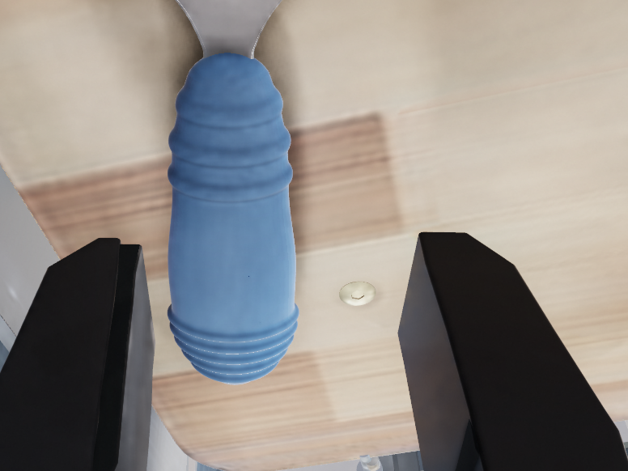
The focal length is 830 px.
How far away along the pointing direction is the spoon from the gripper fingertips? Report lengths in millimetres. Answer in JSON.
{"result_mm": 15}

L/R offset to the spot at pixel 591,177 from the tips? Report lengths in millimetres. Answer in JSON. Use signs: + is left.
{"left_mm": -56}

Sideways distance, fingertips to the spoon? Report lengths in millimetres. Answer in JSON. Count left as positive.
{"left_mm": 8}

